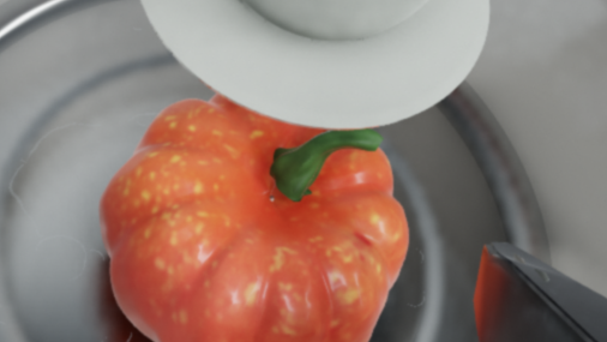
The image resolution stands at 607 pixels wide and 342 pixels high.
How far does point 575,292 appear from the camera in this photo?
114 millimetres

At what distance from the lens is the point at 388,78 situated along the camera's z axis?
0.606 feet

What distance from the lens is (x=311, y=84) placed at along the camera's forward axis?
18.0cm

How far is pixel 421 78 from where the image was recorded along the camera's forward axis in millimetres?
187

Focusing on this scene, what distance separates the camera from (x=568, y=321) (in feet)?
0.35

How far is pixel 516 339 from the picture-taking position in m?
0.12

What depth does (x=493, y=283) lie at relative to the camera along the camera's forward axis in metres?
0.12

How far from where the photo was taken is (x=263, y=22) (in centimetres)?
18.3

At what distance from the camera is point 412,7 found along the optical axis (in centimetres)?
17.7
